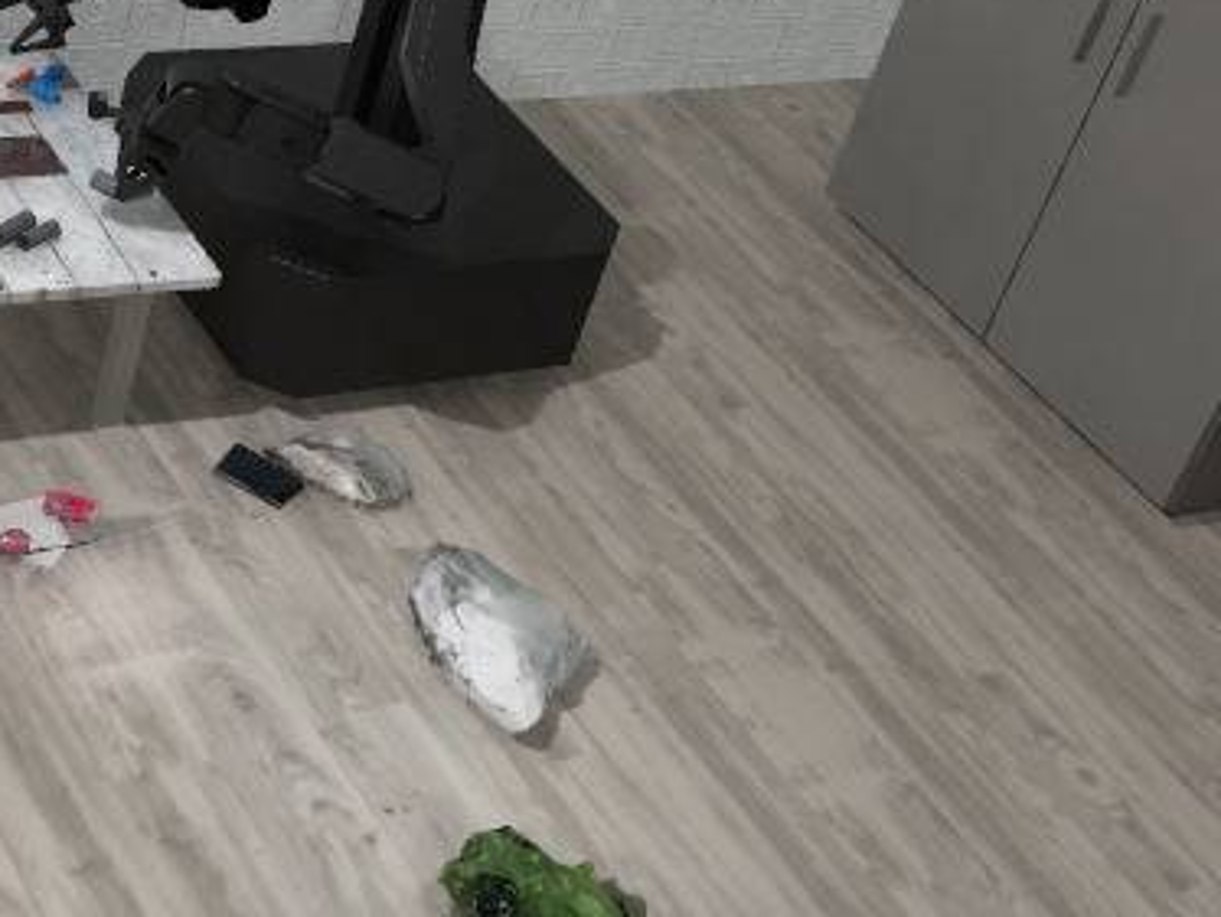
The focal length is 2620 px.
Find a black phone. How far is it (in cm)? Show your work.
Pixel: (243, 465)
Edges: (224, 457), (293, 498)
Span in the image = √((293 - 224)² + (498 - 457)²) = 80 px
True span ≈ 11.4 cm
Depth = focal length × true span / span in the image = 2620 × 11.4 / 80 = 373.4 cm
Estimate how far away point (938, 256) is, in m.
4.397
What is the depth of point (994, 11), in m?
4.224
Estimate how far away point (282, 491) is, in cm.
359.1
